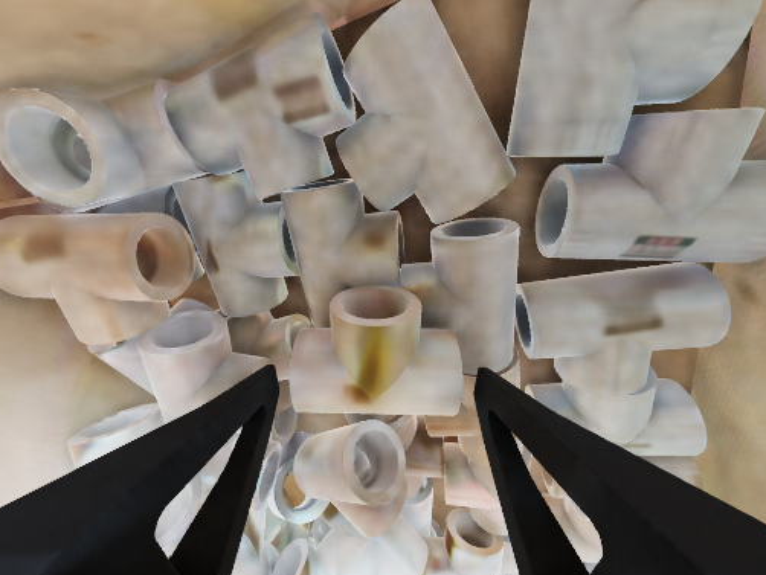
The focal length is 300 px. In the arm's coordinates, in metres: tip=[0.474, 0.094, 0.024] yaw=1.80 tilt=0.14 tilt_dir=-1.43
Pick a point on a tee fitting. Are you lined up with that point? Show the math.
Tee fitting: pixel (397, 139)
Where the gripper would land: (381, 349)
Offset right in the picture ~ 0.005 m
Offset up in the picture ~ 0.081 m
Picture right, in the arm's axes = (cos(yaw), sin(yaw)) = (cos(1.80), sin(1.80)) = (-0.227, 0.974)
Picture up, in the arm's axes = (-sin(yaw), cos(yaw)) = (-0.974, -0.227)
Move = offset right * picture right + offset up * picture up = 0.005 * (-0.227, 0.974) + 0.081 * (-0.974, -0.227) = (-0.080, -0.014) m
New position = tip + move = (0.474, 0.094) + (-0.080, -0.014) = (0.394, 0.080) m
Distance to move = sqrt((-0.080)**2 + (-0.014)**2) = 0.081 m
Lined up (within 0.02 m)? 0.081 >= 0.02, so no
